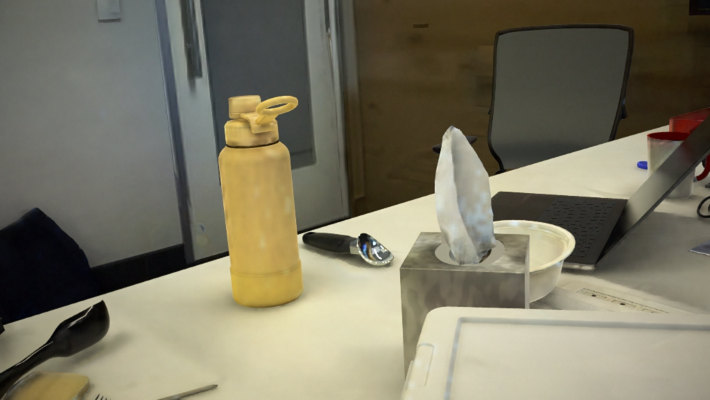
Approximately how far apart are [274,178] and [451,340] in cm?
42.9

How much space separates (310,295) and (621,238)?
0.409 metres

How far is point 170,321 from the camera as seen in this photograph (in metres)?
0.897

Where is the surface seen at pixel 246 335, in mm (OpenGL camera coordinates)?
(-126, -157, -845)

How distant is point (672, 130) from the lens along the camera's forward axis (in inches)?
72.37

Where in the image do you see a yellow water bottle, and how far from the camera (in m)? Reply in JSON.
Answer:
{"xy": [252, 248], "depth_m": 0.902}

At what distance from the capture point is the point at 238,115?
899 mm

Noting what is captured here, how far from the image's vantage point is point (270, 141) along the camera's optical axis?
2.932ft

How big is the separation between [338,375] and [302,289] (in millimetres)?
226

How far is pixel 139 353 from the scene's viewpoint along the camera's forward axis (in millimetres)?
816

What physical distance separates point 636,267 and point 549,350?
0.545 meters

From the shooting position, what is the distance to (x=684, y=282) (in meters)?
0.926

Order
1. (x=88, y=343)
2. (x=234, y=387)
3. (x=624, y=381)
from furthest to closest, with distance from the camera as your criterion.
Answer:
1. (x=88, y=343)
2. (x=234, y=387)
3. (x=624, y=381)

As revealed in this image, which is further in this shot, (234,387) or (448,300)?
(234,387)

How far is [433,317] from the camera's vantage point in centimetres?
55.6

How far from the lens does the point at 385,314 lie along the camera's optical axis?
2.889 feet

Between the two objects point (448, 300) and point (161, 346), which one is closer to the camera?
point (448, 300)

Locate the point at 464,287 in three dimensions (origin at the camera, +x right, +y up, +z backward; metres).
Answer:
(0.098, -0.079, -0.655)
